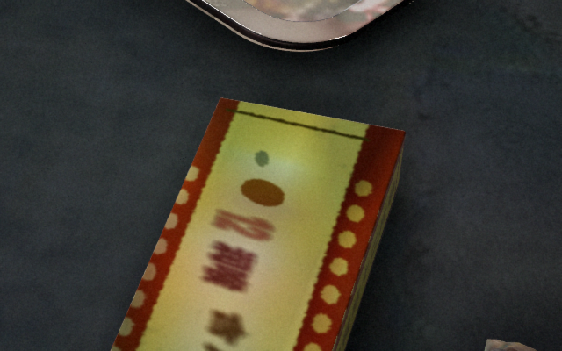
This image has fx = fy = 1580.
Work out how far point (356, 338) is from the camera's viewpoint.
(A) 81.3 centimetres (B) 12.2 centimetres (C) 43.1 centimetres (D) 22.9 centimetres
C
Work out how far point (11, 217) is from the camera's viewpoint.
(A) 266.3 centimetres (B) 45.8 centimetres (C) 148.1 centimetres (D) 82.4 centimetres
B
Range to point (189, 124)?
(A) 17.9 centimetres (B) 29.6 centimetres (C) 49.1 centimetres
C
